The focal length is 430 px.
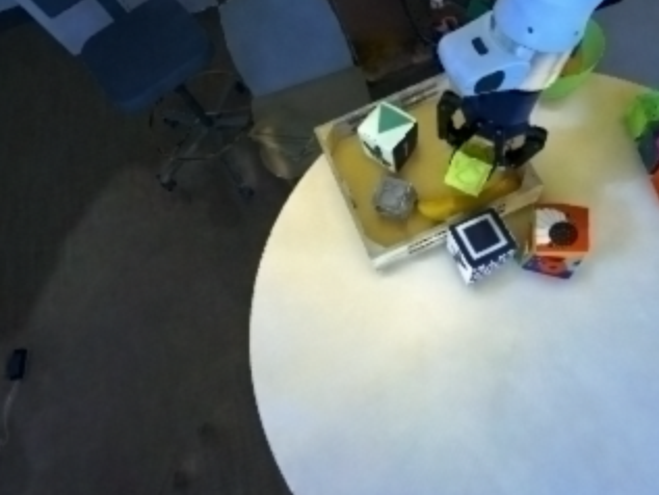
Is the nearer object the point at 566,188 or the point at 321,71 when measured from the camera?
the point at 566,188

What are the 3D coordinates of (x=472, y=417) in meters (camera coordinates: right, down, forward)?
(0.208, 0.246, 0.586)

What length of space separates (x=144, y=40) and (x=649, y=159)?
177.8cm

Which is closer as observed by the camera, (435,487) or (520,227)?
(435,487)

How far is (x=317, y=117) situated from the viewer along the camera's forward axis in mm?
1683

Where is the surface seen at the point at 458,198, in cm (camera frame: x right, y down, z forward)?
(20.9, -7.9, 66.9)

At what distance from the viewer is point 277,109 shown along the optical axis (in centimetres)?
173.0

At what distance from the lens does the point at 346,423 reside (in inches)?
25.00

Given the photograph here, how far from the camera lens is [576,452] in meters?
0.530

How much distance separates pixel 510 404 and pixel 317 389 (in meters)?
0.292

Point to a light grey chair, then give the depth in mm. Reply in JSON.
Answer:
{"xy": [296, 44], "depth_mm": 1641}

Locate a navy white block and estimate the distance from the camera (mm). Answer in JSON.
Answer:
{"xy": [472, 252], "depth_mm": 591}

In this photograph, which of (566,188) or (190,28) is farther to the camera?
(190,28)

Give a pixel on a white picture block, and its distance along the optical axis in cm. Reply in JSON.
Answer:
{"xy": [398, 140], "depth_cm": 69.6}

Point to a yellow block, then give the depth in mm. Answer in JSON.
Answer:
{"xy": [462, 165], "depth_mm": 565}

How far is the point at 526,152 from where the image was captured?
50.0cm

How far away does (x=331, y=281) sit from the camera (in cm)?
72.7

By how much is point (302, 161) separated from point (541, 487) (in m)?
1.325

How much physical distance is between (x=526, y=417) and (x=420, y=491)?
0.183 m

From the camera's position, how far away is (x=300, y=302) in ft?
2.389

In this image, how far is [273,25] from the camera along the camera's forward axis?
1579mm
